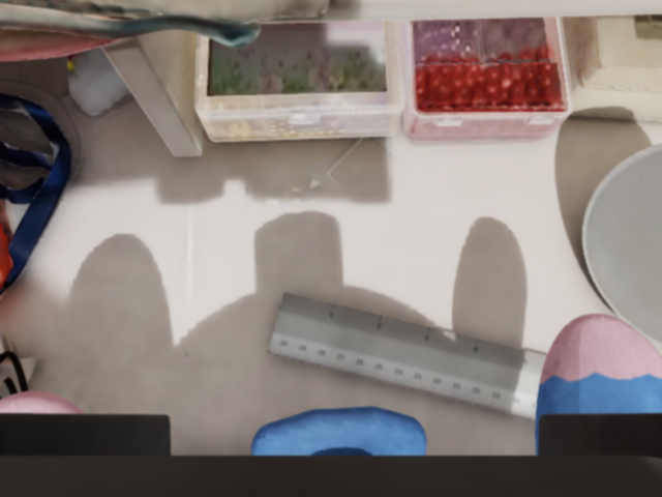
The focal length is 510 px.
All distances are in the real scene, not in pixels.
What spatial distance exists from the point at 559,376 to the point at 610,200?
0.11 metres

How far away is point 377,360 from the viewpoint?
0.26 meters

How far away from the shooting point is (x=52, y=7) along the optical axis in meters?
0.16

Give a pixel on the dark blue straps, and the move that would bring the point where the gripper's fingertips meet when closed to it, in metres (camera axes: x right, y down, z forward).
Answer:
(37,199), offset (-0.160, -0.064, 0.176)

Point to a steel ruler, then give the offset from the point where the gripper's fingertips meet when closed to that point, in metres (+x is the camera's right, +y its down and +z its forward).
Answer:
(503, 368), offset (0.083, 0.023, 0.164)

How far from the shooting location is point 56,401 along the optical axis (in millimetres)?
151

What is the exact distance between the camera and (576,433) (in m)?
0.08

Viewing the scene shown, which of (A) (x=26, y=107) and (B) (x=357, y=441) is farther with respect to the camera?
(A) (x=26, y=107)

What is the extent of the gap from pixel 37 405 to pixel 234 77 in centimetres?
18.3

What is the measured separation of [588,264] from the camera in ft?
0.88

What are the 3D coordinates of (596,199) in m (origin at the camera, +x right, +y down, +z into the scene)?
(0.130, -0.024, 0.253)

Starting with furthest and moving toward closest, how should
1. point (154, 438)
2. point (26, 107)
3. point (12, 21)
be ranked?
point (26, 107)
point (12, 21)
point (154, 438)

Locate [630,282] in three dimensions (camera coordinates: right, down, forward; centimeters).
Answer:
(14.6, 1.6, 25.0)

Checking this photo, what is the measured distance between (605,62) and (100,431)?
0.906 feet

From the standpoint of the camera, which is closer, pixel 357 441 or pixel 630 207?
pixel 357 441

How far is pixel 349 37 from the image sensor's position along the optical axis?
27.4 cm

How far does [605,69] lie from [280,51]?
166mm

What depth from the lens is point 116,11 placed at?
16.2 centimetres

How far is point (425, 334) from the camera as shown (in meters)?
0.27
